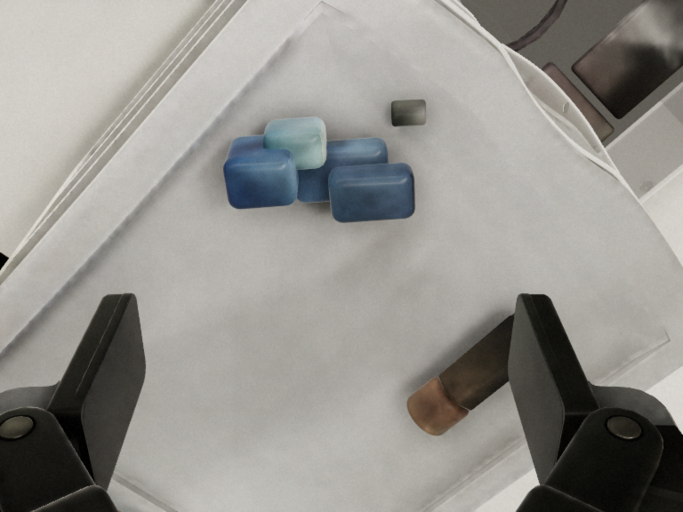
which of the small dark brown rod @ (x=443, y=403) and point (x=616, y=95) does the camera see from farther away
Point (x=616, y=95).
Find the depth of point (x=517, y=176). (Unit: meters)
0.217 meters.
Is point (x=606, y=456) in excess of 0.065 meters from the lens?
Yes.
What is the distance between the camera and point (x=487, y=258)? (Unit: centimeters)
23.3 centimeters.
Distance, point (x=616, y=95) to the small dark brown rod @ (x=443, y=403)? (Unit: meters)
0.156 meters.
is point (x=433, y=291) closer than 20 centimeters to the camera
No.
